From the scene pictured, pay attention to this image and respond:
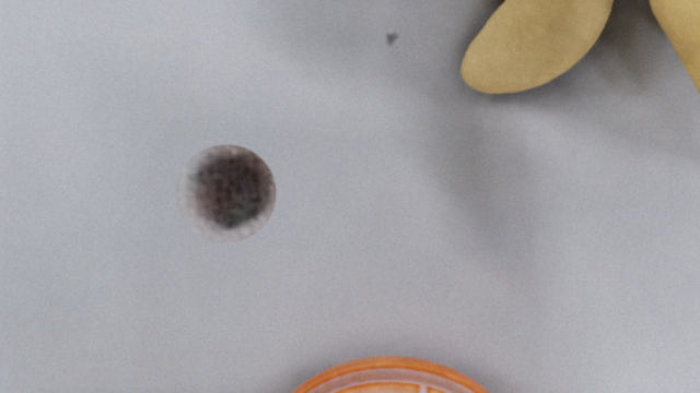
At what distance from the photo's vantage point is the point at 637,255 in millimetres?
166

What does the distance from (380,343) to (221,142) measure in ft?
0.195

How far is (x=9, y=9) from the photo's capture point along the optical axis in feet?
0.557

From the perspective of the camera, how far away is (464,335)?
0.551 ft

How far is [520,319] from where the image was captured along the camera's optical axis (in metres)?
0.167

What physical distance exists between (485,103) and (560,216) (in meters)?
0.031

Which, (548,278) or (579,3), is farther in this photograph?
(548,278)

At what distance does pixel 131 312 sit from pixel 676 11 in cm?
13.0

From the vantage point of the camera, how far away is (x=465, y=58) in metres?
0.157

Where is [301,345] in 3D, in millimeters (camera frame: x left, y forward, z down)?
(11, 169, 35)

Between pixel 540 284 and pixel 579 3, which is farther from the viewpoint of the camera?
pixel 540 284

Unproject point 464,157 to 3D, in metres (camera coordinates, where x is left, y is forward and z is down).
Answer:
(-0.026, 0.167, -0.009)

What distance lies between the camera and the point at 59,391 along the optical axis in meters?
0.172

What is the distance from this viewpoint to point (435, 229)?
0.167 metres

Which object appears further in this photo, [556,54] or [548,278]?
[548,278]

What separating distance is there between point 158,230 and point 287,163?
0.034 m

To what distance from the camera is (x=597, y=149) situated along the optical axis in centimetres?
16.5

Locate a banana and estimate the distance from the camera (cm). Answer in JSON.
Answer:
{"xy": [515, 37], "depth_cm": 14.4}
